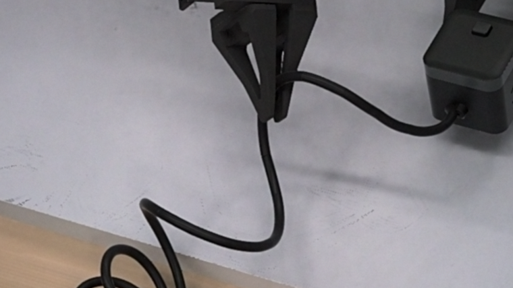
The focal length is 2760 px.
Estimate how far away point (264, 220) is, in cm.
197.5
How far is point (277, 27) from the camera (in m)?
1.929
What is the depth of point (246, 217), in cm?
197.9
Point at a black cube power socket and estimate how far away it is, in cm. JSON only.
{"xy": [464, 46], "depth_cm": 194.1}
